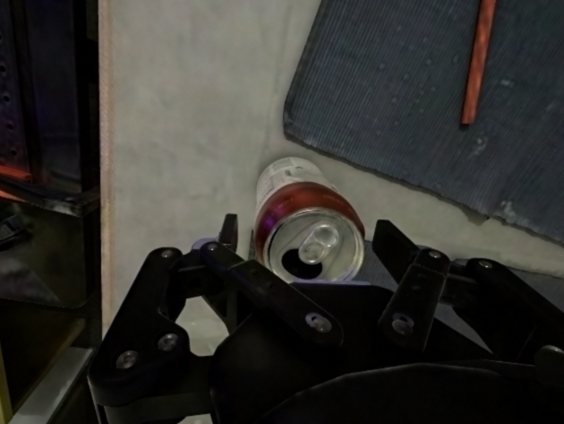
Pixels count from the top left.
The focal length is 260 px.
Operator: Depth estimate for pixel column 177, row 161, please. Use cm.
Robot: approx. 23.5 cm
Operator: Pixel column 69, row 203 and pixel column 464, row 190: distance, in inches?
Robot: approx. 14.9 in
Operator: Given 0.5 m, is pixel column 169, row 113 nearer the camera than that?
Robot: yes
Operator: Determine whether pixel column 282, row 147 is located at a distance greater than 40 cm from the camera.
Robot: no
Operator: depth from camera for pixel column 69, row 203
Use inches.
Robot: approx. 8.8 in
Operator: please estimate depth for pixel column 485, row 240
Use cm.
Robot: approx. 29.2 cm
